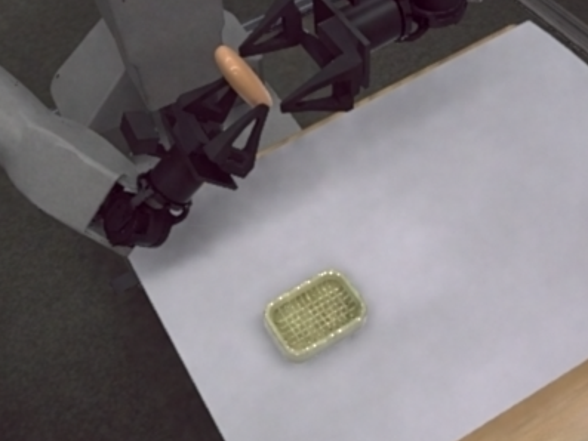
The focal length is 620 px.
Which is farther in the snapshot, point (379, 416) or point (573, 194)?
point (573, 194)

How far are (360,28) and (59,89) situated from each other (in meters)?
0.972

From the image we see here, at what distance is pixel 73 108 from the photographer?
1347mm

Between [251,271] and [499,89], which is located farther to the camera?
[499,89]

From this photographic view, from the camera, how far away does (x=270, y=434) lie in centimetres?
75.6

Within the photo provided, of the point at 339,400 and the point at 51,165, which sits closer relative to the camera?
the point at 51,165

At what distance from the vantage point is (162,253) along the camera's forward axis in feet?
2.921

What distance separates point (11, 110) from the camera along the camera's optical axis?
2.254 ft

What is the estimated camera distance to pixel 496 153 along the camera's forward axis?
3.190 feet

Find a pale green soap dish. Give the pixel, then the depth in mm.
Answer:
[314,315], 820 mm

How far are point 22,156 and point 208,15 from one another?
18.31 inches

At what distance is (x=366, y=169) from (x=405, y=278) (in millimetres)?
191

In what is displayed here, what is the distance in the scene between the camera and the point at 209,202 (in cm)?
93.6

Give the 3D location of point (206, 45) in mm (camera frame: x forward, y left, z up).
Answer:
(1076, 154, 308)

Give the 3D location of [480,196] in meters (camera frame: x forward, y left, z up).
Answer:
(0.932, -0.271, 0.035)

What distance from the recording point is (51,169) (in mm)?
687

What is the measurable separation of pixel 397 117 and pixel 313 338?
407 mm

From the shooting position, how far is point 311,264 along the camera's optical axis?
2.881 feet
